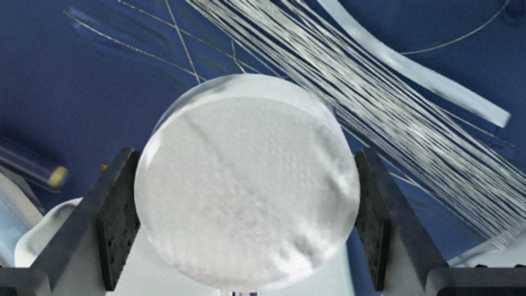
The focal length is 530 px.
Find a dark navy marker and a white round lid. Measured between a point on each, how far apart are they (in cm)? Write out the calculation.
Dark navy marker: pixel (13, 155), depth ≈ 32.3 cm
White round lid: pixel (266, 216), depth ≈ 16.5 cm
Offset across the image ≈ 15.5 cm
Depth offset = 32.3 - 16.5 = 15.8 cm
Straight-line distance = sqrt(offset across the image^2 + depth offset^2) = sqrt(15.5^2 + 15.8^2) = 22.1 cm
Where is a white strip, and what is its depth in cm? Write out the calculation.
Pixel: (331, 6)
Opposite edges: (322, 6), (505, 126)
Span in pixels = sqrt((505 - 322)^2 + (126 - 6)^2) = 219 px
True span ≈ 12.9 cm
Distance = focal length * true span / span in pixels = 530 * 12.9 / 219 = 31.2 cm
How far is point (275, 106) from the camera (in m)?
0.151
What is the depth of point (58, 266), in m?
0.115
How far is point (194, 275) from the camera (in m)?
0.174
